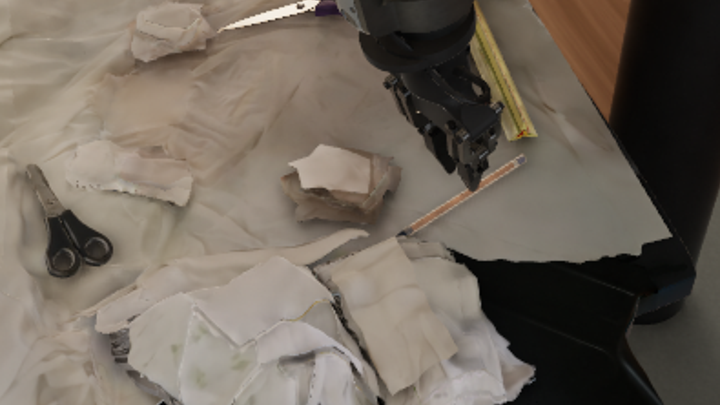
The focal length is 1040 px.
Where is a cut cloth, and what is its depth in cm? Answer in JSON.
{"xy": [168, 186], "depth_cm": 89.9}
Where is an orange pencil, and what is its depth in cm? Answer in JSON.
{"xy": [412, 227], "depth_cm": 84.0}
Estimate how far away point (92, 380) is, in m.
0.745
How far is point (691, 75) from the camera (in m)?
1.010
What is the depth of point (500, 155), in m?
0.896
